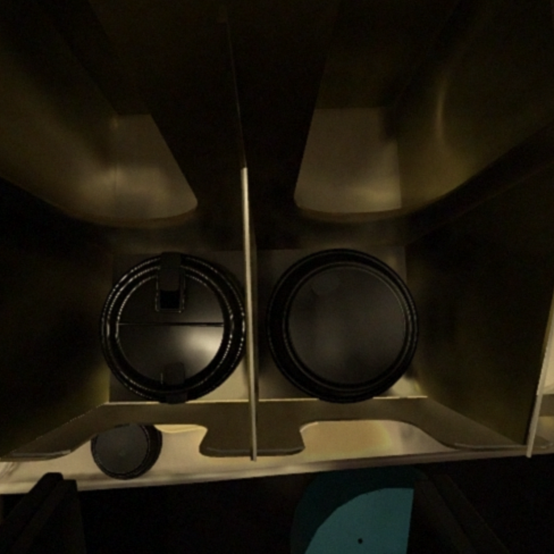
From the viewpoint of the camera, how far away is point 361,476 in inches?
39.95

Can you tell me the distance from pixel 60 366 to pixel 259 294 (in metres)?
0.121

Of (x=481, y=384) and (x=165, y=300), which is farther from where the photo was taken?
(x=165, y=300)

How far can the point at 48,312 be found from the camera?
0.157m

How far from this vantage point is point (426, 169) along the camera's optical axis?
0.203 meters

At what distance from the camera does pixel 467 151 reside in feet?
0.536

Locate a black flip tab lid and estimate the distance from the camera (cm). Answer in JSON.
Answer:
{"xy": [167, 290], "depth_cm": 19.2}

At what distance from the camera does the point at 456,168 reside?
0.172m

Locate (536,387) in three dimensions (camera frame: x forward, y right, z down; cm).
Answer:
(12.6, 9.2, 4.0)

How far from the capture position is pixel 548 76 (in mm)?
118

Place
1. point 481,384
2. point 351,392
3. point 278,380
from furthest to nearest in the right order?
1. point 278,380
2. point 351,392
3. point 481,384

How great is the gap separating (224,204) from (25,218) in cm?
8.9

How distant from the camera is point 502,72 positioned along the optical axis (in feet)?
0.458

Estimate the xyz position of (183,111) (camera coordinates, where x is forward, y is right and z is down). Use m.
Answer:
(0.078, -0.022, -0.038)

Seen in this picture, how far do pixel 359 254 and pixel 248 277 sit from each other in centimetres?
11.1

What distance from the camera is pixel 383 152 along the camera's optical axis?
9.63 inches

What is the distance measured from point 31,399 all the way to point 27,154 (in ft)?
0.358

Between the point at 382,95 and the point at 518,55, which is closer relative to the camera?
the point at 518,55
